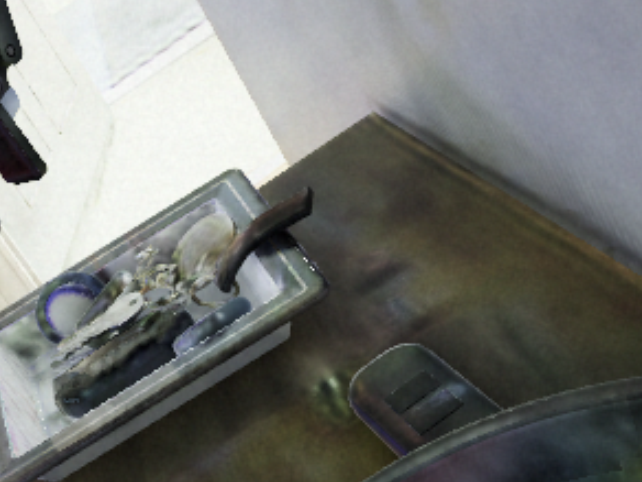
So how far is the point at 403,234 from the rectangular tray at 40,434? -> 7.1in
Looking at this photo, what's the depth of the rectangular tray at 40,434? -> 20.9in
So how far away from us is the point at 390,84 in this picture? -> 23.5in
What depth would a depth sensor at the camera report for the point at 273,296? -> 20.2in
